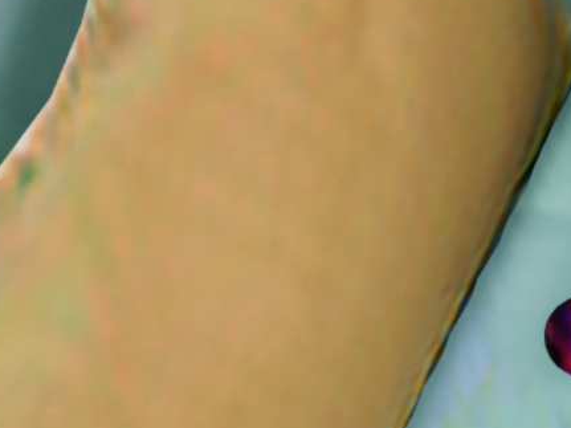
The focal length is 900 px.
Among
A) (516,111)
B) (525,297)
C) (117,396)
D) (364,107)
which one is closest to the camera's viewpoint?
(117,396)

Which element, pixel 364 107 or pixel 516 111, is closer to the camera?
pixel 364 107

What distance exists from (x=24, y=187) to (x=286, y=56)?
92 mm

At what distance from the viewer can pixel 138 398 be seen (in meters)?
0.265

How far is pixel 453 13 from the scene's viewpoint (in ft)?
1.133

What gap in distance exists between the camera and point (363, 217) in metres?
0.315

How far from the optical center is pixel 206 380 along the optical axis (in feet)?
0.908

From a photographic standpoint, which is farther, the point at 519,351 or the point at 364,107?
the point at 519,351

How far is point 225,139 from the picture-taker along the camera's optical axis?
282 mm

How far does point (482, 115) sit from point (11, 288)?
196mm

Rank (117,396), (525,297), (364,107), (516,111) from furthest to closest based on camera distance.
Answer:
(525,297) → (516,111) → (364,107) → (117,396)

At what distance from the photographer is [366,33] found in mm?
316

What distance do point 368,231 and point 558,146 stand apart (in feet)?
0.521

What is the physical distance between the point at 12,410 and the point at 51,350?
19 millimetres

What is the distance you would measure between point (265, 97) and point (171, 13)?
38 millimetres

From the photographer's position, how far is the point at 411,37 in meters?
0.330

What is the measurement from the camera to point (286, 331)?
29.5 centimetres

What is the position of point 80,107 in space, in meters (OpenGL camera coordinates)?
(-0.059, 0.031, -0.270)

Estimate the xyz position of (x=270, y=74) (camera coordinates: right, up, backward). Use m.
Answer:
(-0.004, 0.044, -0.292)

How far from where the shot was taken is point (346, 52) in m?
0.310

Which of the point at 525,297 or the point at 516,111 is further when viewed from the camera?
the point at 525,297

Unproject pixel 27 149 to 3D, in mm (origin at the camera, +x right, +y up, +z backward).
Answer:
(-75, 19, -273)

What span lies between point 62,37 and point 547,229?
8.99 inches
